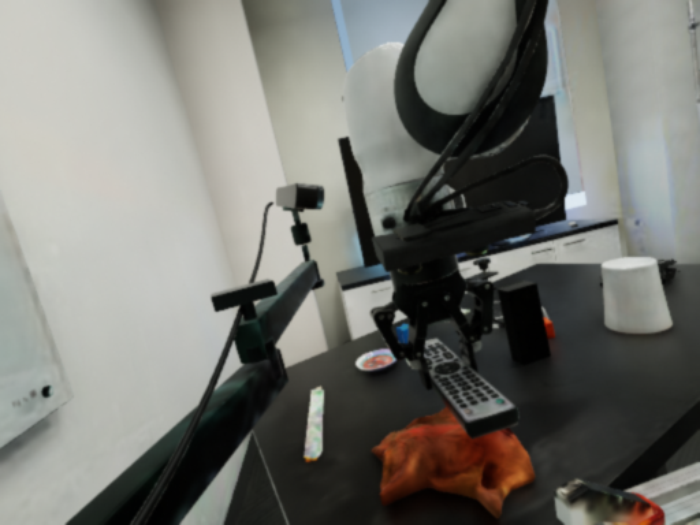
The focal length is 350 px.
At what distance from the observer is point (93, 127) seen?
1110 mm

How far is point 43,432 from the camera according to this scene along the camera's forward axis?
0.680 metres

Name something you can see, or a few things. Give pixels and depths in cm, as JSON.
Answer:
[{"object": "white remote control", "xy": [481, 397], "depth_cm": 32.8}, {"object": "orange cloth", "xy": [429, 442], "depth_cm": 40.2}, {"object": "long thin whitish strip", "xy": [315, 446], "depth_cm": 47.8}, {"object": "black box", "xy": [528, 343], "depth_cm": 55.7}]

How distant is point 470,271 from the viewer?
2232mm

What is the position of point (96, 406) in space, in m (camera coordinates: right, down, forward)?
(-0.609, 0.346, 0.834)

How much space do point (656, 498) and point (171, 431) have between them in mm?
391

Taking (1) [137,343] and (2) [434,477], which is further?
(1) [137,343]

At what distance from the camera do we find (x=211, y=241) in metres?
2.028

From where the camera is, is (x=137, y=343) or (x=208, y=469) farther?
(x=137, y=343)

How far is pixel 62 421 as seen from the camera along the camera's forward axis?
72.9 cm

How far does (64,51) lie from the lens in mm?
1057

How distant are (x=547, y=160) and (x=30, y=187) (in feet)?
3.398

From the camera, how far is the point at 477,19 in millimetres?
212

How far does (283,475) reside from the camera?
444 mm

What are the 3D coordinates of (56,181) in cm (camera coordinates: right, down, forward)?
(-74.9, -20.8, 88.7)

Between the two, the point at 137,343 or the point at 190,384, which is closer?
the point at 137,343

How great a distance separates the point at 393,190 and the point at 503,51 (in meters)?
0.149

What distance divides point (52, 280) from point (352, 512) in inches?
32.98
